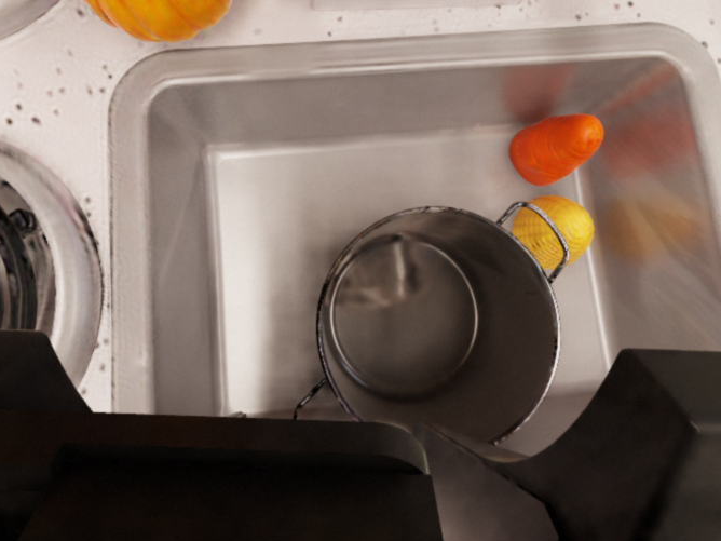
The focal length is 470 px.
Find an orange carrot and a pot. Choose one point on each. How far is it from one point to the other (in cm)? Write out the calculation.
Orange carrot: at (533, 161), depth ~ 23.3 cm
Pot: at (466, 351), depth ~ 24.1 cm
Offset in the image plane ~ 10.1 cm
Depth offset = 24.1 - 23.3 = 0.8 cm
Straight-line distance = sqrt(offset in the image plane**2 + depth offset**2) = sqrt(10.1**2 + 0.8**2) = 10.1 cm
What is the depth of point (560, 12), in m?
0.199
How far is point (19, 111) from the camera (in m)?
0.183
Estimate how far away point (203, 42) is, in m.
0.190
